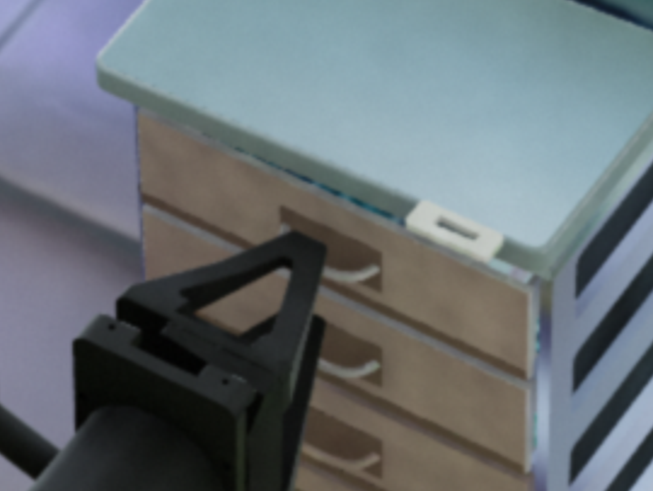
1. how far is it the spot at (634, 465) to the spot at (15, 419)
Answer in centimeters. Digits only.
29
2. camera to the spot at (499, 284) distance pls
Answer in centimeters. Digits only.
208
3. What's the distance from my viewpoint to the spot at (259, 402)? Answer in centimeters. Digits only.
202
4. What distance is the spot at (555, 380) from the camera at? Answer in centimeters. Digits only.
211
5. In this image, is the spot at (310, 204) over 120 centimetres away from the camera? (Y/N)
Y
6. In this picture, how far from the camera is the spot at (400, 393)? Answer in centimeters. Digits only.
215
7. How far into the scene is the spot at (634, 465), counting from the camera? Answer in centimeters. Digits only.
225
8. The spot at (15, 419) closer than 400 centimetres to the lens? (Y/N)
Y
